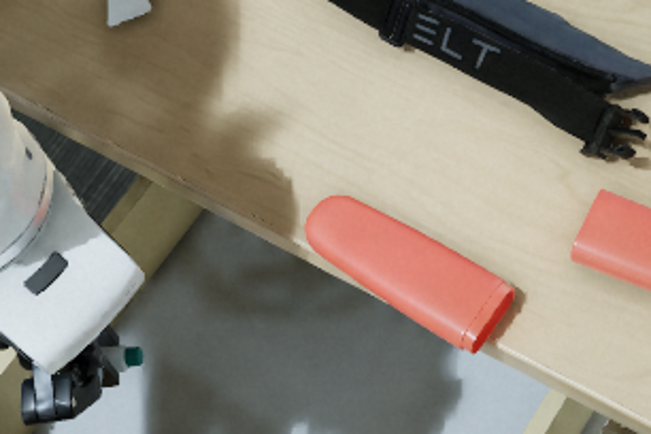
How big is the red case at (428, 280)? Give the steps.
Physical size: about 12.0 cm
Edge pixels: (313, 209), (497, 324)
Size in the image = sqrt((497 - 313)^2 + (324 - 209)^2) = 217 px
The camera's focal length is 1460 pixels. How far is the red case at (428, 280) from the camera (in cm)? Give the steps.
Depth = focal length * physical size / size in the image = 1460 * 12.0 / 217 = 80.7 cm
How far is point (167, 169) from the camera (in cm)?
84.5
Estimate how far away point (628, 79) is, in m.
0.810
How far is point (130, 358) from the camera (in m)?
0.871
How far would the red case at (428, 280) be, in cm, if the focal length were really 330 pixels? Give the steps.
Depth = focal length * physical size / size in the image = 330 * 12.0 / 217 = 18.2 cm
